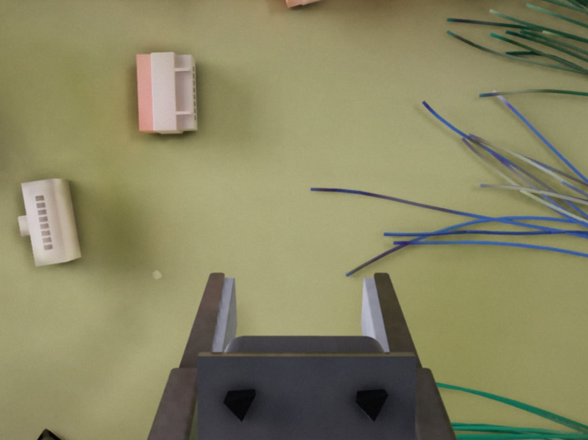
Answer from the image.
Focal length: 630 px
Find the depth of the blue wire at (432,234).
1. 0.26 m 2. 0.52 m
1. 0.26 m
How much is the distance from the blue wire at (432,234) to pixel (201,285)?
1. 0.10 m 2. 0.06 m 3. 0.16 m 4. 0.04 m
1. 0.10 m
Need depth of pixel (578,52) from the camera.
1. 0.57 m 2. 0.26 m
2. 0.26 m
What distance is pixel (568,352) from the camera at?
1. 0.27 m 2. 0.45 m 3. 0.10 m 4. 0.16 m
1. 0.27 m
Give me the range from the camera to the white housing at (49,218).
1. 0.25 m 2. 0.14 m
1. 0.25 m
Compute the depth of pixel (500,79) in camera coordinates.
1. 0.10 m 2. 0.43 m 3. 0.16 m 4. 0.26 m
4. 0.26 m
